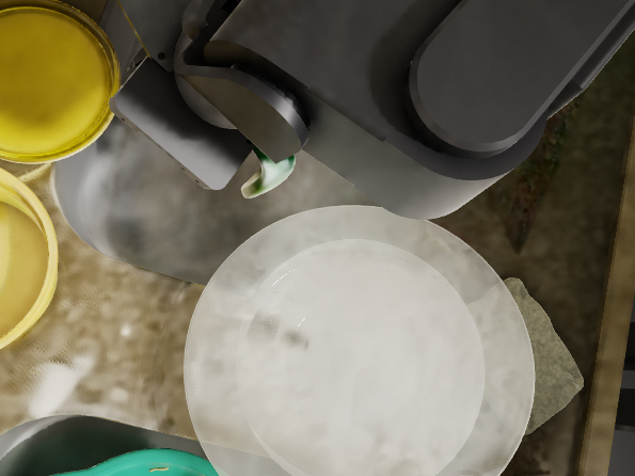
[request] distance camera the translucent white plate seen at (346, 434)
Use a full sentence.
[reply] The camera depth at the translucent white plate seen at (346, 434) is 410 mm.
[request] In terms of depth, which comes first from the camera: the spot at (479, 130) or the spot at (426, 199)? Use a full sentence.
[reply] Between the spot at (479, 130) and the spot at (426, 199), the one more in the foreground is the spot at (479, 130).
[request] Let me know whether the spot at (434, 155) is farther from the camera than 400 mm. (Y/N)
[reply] N
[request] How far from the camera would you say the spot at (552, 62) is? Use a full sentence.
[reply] From where the picture was taken, the spot at (552, 62) is about 207 mm away.
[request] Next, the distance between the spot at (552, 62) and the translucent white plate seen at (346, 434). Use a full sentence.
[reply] In the real scene, the spot at (552, 62) and the translucent white plate seen at (346, 434) are separated by 277 mm, point to point.
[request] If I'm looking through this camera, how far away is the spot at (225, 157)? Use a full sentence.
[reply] The spot at (225, 157) lies at roughly 315 mm from the camera.
